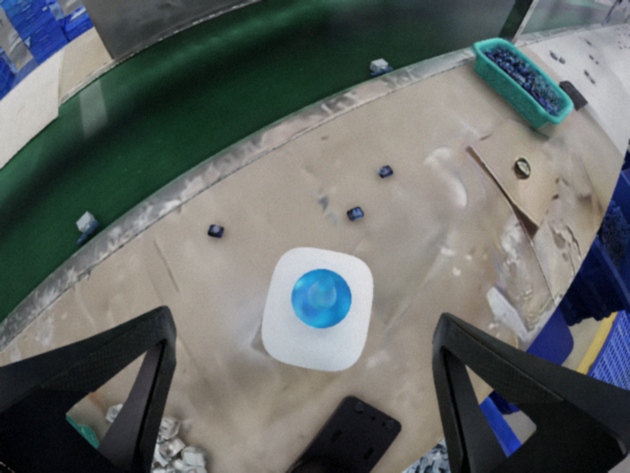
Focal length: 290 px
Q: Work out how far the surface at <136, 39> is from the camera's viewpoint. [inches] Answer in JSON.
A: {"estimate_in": 17.7}
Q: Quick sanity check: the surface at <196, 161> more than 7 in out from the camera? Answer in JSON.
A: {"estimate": true}
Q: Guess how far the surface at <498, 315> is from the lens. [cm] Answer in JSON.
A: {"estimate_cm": 29.3}
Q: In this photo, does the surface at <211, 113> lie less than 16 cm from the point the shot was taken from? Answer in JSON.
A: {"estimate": false}
